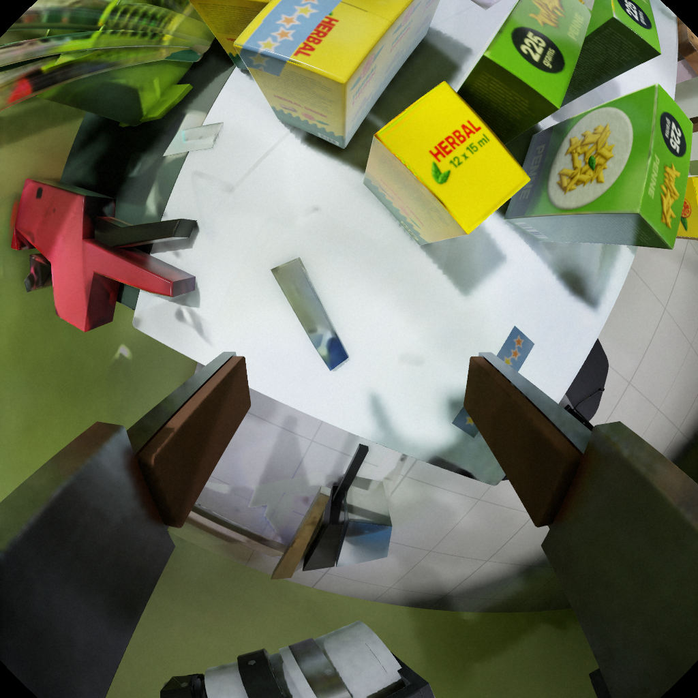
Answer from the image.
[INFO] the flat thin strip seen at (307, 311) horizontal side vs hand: left
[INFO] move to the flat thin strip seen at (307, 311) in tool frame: left by 3.8 cm, down by 1.6 cm and forward by 17.5 cm
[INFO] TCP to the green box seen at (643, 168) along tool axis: 3.9 cm
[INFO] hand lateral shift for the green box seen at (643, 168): right by 14.1 cm
